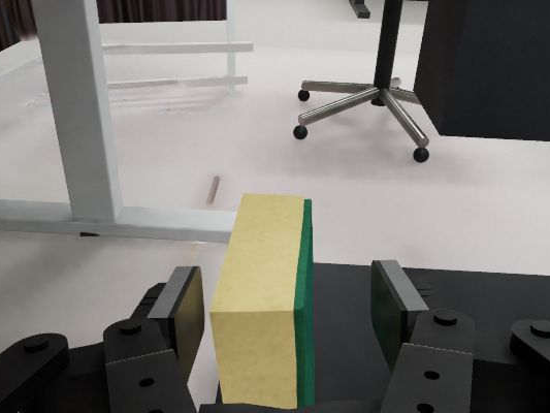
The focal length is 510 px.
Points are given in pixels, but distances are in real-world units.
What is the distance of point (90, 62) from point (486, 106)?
589 mm

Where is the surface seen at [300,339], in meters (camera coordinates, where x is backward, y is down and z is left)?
(-0.157, 0.041, -0.008)

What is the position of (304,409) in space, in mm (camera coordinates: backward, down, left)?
(-86, 34, -5)

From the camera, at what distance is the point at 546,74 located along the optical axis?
446 millimetres

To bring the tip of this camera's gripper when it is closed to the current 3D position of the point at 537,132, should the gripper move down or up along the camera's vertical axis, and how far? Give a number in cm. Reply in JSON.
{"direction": "up", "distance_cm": 9.6}

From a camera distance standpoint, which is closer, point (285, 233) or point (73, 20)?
point (285, 233)

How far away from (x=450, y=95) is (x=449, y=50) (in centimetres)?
4.3

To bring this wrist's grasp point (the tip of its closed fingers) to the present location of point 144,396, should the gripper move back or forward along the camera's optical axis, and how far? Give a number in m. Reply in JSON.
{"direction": "back", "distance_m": 0.074}

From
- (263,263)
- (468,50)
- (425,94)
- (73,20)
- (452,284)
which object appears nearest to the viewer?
(263,263)

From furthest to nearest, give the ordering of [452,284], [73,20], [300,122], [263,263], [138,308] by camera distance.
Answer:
[300,122]
[73,20]
[452,284]
[263,263]
[138,308]

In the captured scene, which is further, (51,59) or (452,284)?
(51,59)

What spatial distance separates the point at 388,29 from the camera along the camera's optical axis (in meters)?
1.341

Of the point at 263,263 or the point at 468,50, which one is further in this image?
the point at 468,50

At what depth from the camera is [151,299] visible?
0.139m

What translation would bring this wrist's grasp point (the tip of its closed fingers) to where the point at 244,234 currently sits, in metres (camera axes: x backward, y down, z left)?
(-0.029, -0.017, 0.015)

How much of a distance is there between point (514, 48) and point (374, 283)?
0.370 meters

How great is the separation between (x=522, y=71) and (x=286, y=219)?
0.353 m

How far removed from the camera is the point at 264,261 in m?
0.169

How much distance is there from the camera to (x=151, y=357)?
0.091 metres

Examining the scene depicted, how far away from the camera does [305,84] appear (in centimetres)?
159.4

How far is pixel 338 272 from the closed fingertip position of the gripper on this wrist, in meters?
0.497

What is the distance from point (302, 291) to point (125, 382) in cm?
8.0

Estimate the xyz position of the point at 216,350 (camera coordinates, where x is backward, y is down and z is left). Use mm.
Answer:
(-157, 44, 18)

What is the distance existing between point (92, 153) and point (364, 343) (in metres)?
0.568

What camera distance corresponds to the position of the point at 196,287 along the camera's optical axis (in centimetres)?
14.8

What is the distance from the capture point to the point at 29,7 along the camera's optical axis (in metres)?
1.298

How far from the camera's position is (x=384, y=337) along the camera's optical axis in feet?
0.456
